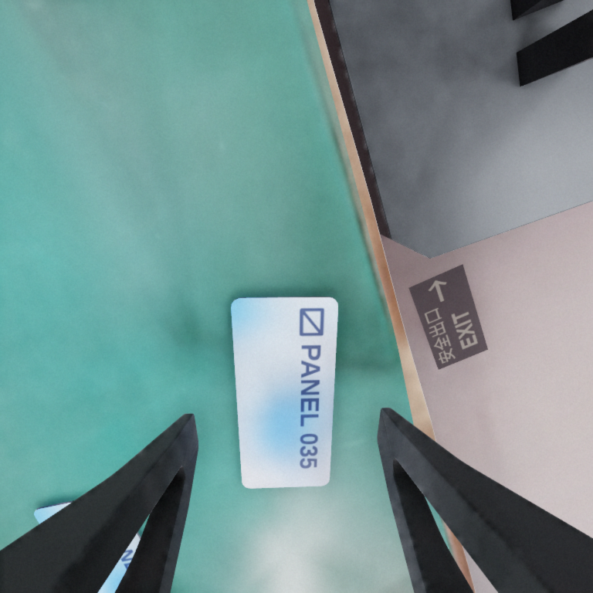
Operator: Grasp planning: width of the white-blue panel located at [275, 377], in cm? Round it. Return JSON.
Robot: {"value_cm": 4}
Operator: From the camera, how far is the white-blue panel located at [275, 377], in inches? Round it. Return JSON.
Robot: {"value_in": 5}
